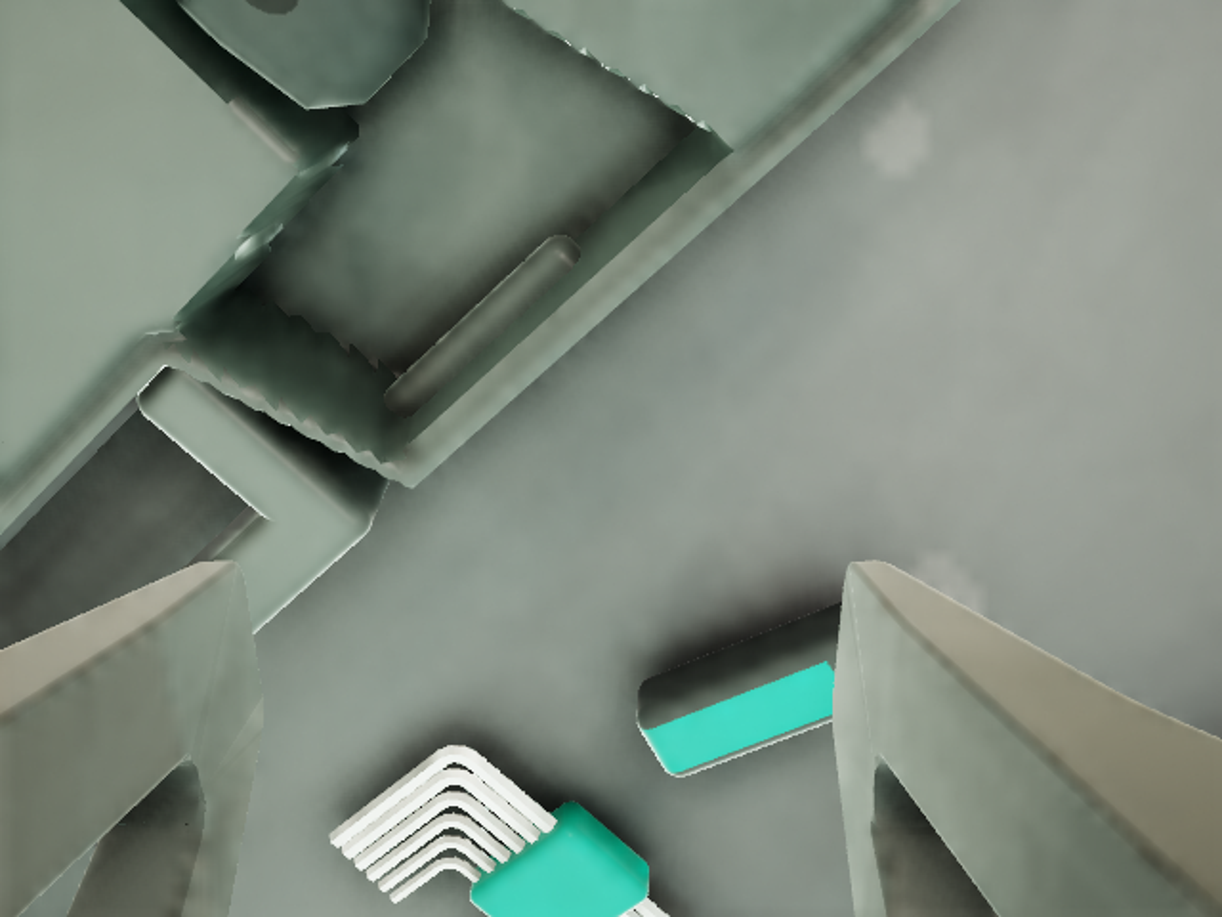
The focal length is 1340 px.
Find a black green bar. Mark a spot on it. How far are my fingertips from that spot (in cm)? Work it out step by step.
Where the fingertips would meet: at (546, 636), depth: about 9.8 cm
Black green bar: at (674, 705), depth: about 19.9 cm
Forward = object depth - fingertip depth = 19.9 - 9.8 = 10.1 cm
Right of the fingertips: about 1.4 cm
Down from the fingertips: about 2.4 cm
Total distance = sqrt(forward^2 + right^2 + down^2) = sqrt(10.1^2 + 1.4^2 + 2.4^2) = 10.5 cm
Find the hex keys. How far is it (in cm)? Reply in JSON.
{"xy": [573, 847], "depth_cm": 21.5}
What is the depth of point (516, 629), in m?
0.21
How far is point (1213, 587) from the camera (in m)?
0.20
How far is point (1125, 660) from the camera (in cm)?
20.5
